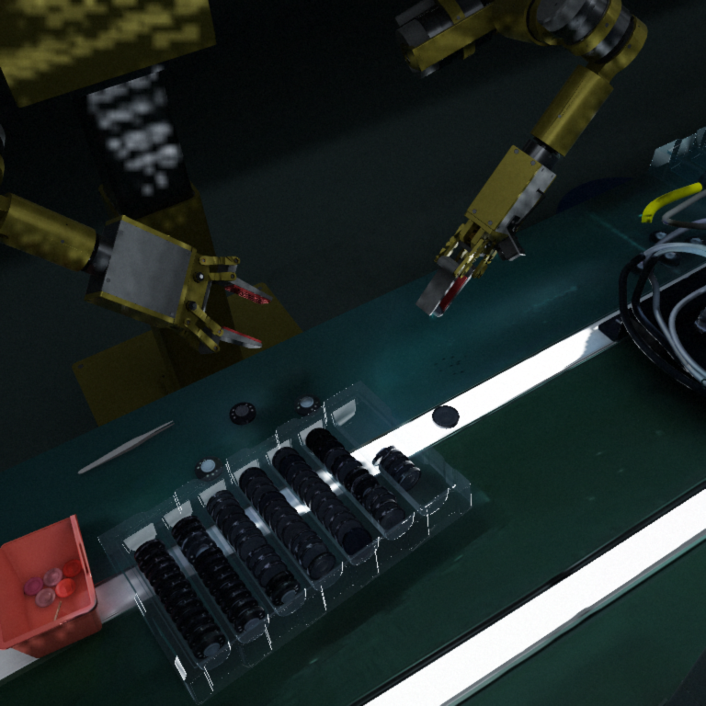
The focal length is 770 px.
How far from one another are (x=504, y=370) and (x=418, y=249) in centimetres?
139.0

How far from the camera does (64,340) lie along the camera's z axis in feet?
7.351

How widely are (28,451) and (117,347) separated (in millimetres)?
425

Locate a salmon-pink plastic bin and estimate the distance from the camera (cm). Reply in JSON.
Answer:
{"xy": [64, 538], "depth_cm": 90.4}

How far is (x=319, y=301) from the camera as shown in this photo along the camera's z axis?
2276 mm

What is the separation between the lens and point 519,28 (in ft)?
3.014

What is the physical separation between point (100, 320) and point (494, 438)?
63.61 inches

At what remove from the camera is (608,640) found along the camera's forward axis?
2.636ft

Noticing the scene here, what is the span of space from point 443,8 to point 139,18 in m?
0.416

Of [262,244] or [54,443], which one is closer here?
[54,443]

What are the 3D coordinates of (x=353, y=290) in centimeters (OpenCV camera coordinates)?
(0.1, -18.6, 229.8)

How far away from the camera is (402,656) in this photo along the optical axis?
807mm

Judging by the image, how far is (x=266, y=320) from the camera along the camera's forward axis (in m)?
1.827

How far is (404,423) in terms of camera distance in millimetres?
1012

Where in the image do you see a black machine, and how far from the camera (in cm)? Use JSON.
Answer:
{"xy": [682, 313], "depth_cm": 103.5}

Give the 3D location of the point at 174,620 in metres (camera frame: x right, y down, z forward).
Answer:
(-0.193, 0.288, 0.827)

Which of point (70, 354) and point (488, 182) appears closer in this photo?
point (488, 182)

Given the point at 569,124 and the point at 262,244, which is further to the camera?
the point at 262,244

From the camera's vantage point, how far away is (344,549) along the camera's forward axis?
870 mm
